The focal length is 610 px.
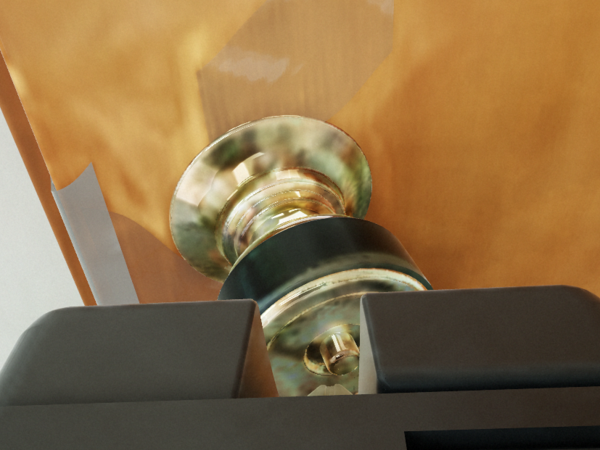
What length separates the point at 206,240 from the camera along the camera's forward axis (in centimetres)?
19.2

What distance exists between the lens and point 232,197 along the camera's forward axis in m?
0.181

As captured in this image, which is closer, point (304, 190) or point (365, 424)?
point (365, 424)

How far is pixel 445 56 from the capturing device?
18.4cm

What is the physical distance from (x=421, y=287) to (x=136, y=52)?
3.66 inches

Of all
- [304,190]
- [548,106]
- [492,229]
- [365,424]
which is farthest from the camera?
[492,229]

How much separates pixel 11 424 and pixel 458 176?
19.3 cm

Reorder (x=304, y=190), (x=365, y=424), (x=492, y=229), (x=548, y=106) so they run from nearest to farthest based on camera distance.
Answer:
1. (x=365, y=424)
2. (x=304, y=190)
3. (x=548, y=106)
4. (x=492, y=229)

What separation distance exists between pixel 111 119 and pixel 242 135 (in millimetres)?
37

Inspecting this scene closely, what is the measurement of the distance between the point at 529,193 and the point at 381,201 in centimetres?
6.2

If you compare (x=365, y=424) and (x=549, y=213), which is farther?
(x=549, y=213)

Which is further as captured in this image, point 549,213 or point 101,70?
point 549,213

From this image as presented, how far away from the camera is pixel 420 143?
202 mm

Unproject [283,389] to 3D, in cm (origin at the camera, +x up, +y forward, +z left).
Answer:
(-4.2, 15.7, 0.4)

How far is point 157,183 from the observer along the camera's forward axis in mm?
181

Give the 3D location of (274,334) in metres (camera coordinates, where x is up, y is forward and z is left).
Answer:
(-0.025, 0.141, 0.006)

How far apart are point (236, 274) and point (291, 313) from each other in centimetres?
2.0

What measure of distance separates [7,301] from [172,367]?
388mm

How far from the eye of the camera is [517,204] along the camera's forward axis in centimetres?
23.5

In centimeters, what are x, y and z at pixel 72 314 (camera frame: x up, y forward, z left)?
(-0.7, 5.1, 1.9)

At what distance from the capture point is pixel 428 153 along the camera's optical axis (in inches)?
8.09

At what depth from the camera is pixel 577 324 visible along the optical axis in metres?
0.046

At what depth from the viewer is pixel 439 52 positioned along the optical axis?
0.182 meters
